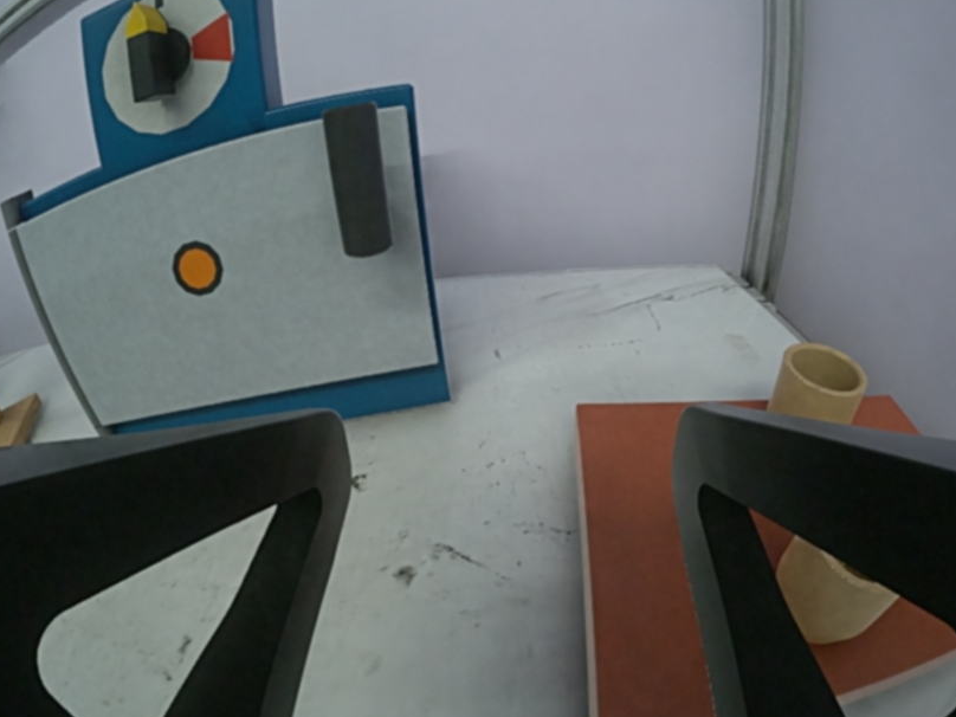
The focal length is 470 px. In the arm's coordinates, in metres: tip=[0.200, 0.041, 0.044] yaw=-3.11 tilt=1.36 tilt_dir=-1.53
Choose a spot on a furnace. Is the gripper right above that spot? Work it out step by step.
Furnace: pixel (286, 258)
Spot straight below the gripper: (523, 665)
Offset right in the image ≈ -0.091 m
Offset up in the image ≈ 0.111 m
Image right, in the arm's axes = (cos(yaw), sin(yaw)) = (cos(-3.11), sin(-3.11)) = (-1.000, -0.032)
Image up, in the arm's axes = (-sin(yaw), cos(yaw)) = (0.032, -1.000)
Move = offset right * image right + offset up * image up = -0.091 * (-1.000, -0.032) + 0.111 * (0.032, -1.000) = (0.095, -0.108) m
Goal = tip + move = (0.200, 0.041) + (0.095, -0.108) = (0.295, -0.067) m
Length of the move = sqrt(0.095^2 + (-0.108)^2) = 0.144 m
Lined up (within 0.02 m)? 0.144 >= 0.02, so no
